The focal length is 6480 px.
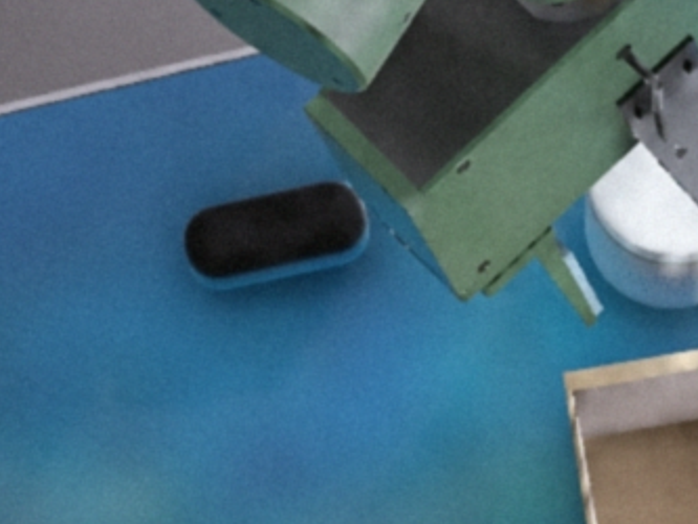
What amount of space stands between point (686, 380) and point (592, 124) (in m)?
0.126

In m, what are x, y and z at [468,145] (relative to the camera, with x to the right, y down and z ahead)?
(0.031, -0.030, 1.674)

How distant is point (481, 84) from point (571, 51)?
25mm

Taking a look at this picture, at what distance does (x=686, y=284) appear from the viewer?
1.858 metres

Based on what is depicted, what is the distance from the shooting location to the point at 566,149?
1.712 m

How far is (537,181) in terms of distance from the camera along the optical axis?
67.45 inches

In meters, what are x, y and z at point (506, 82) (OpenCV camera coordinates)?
(0.041, -0.046, 1.678)

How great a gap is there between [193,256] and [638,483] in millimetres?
147

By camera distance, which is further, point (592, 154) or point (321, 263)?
point (321, 263)

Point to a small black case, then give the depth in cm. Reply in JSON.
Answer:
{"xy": [235, 242], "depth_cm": 187.4}

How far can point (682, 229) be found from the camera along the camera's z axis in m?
1.805

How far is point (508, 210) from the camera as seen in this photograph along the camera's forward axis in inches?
67.45

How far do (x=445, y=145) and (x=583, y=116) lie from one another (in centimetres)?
4.8

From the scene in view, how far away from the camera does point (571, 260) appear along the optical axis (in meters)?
1.788

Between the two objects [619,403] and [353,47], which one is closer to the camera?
[353,47]

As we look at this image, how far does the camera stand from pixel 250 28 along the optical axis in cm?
155.8

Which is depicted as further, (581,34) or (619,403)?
(619,403)

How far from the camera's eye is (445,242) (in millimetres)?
1700
